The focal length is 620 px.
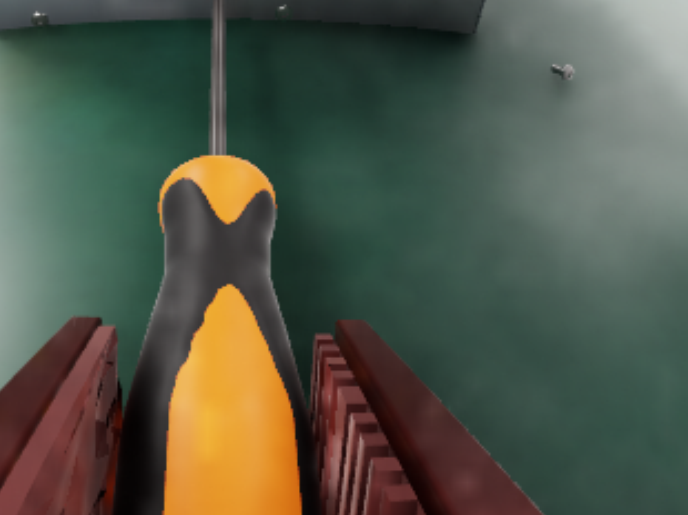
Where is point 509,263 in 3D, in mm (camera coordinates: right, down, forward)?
(35, 1, 127)

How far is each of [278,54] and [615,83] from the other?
0.11m

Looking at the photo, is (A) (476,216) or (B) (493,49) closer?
(A) (476,216)

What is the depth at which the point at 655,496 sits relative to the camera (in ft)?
0.32

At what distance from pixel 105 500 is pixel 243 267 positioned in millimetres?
34

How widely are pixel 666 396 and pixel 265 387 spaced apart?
9.0 cm

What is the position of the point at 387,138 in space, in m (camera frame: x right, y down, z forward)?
(0.011, -0.028, 0.146)

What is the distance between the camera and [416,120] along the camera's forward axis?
0.501ft

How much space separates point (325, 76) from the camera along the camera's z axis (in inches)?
6.26

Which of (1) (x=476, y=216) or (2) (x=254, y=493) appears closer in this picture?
(2) (x=254, y=493)

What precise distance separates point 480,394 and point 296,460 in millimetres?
53

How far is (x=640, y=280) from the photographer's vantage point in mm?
132

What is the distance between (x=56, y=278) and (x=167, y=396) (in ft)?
0.19

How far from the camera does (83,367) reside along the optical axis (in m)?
0.06

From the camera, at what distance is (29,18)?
0.513 ft

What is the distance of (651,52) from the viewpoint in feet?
0.69

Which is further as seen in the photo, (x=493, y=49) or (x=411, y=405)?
(x=493, y=49)

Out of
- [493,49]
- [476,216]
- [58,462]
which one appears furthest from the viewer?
[493,49]

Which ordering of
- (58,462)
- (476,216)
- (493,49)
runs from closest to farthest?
(58,462) < (476,216) < (493,49)

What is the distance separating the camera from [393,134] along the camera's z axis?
0.15 metres

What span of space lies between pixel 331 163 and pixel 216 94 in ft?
0.11

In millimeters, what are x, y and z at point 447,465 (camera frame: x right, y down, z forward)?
(8, 15, 42)

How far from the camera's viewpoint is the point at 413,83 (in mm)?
164
